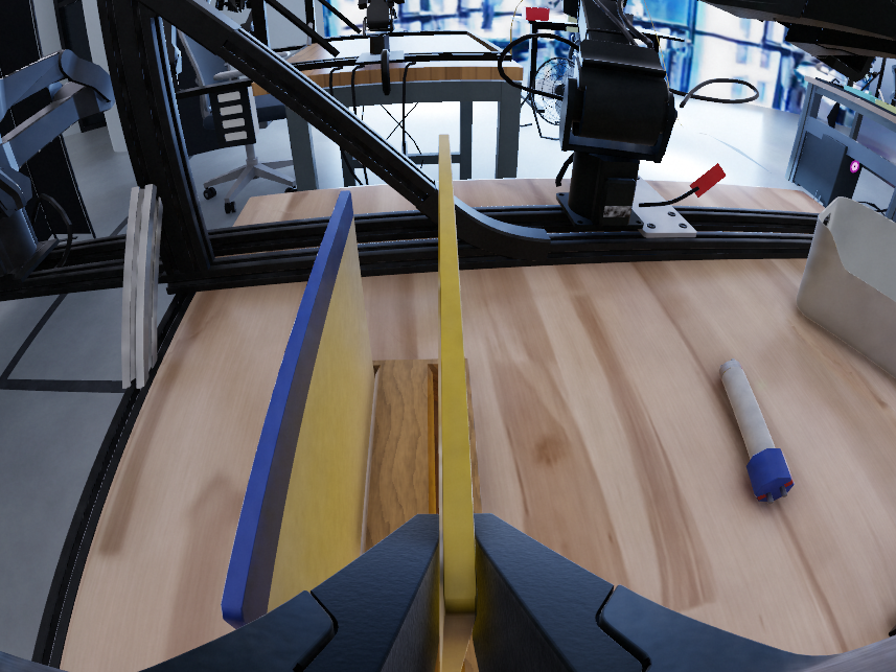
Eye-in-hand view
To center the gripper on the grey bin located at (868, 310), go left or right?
right

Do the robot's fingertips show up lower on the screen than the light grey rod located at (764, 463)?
yes

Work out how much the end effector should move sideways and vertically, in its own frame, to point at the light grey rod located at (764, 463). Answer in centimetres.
right 16.8, down 4.4

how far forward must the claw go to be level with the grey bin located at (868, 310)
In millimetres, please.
202

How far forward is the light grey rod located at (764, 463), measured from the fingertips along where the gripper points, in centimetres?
13.1

